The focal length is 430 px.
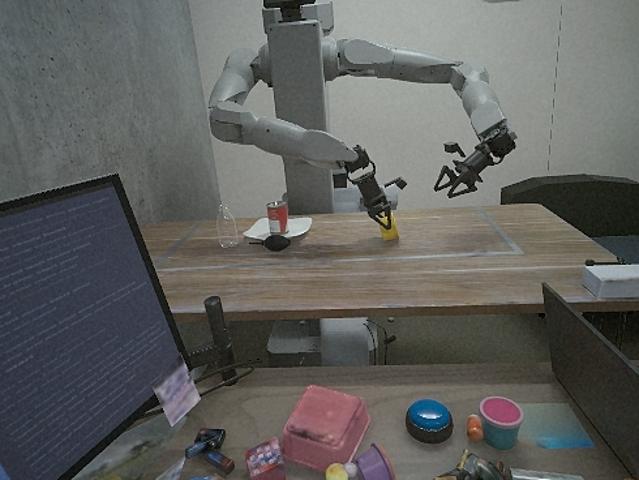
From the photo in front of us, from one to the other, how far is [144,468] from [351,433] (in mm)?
371

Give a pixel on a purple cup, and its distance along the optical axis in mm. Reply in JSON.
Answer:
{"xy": [373, 471], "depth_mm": 648}

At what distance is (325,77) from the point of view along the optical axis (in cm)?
160.9

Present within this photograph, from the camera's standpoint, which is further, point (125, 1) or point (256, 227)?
point (125, 1)

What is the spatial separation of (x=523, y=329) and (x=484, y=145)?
149.6cm

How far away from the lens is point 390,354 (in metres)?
2.22

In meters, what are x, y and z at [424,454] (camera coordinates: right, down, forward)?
(0.181, 0.369, 0.737)

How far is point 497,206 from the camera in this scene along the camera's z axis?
1.56 m

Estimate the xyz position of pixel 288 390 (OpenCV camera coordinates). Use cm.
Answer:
(-6.6, 32.4, 91.8)

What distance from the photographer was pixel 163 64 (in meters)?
1.91

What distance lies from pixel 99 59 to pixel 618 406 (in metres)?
1.66

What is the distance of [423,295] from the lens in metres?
0.97

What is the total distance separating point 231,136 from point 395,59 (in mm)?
680

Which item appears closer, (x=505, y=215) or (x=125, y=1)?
(x=505, y=215)

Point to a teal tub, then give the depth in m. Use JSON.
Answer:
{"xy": [509, 418], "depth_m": 0.720}

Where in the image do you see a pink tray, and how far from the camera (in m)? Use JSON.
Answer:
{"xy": [316, 415], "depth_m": 0.770}

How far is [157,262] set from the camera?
50.78 inches

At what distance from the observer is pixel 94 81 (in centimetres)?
139.7

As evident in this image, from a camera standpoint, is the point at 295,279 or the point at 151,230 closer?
the point at 295,279

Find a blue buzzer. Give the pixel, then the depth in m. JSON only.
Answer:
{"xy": [430, 423], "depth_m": 0.751}

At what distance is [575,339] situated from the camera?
733 mm
